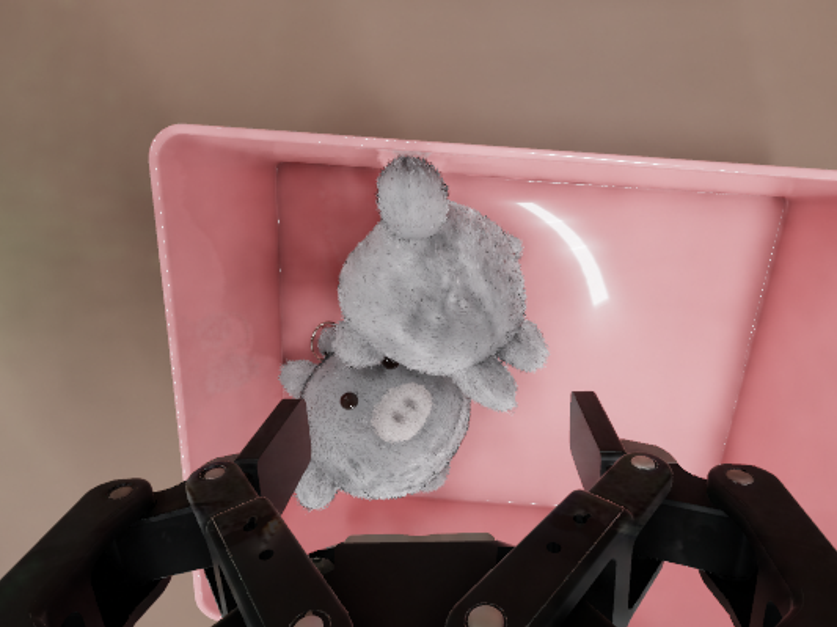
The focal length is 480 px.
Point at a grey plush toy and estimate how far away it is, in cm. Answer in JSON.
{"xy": [457, 319], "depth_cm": 21.8}
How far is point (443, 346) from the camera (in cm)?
22.5
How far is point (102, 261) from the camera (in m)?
0.30
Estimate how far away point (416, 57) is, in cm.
26.5
